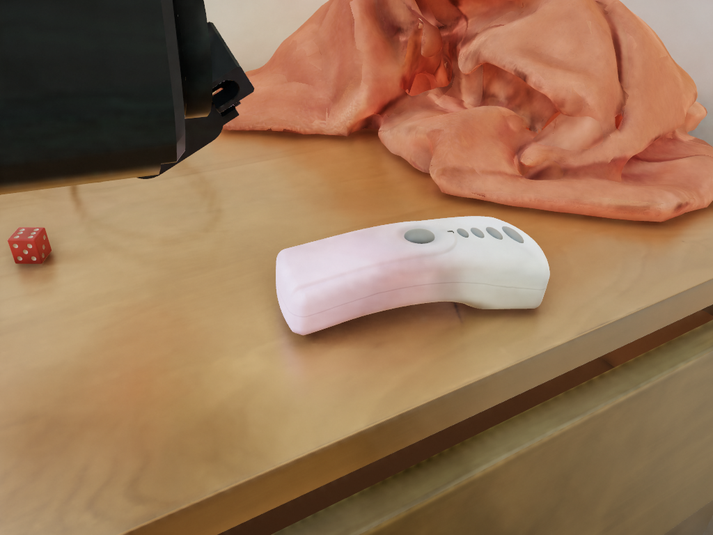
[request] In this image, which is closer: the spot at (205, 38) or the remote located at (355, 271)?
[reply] the spot at (205, 38)
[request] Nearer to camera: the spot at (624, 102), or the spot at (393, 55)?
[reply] the spot at (624, 102)
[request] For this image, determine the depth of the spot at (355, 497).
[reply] approx. 10.4 inches
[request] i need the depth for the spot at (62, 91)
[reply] approx. 3.9 inches
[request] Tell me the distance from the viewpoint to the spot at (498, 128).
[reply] approx. 17.1 inches
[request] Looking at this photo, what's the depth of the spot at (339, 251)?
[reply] approx. 11.3 inches
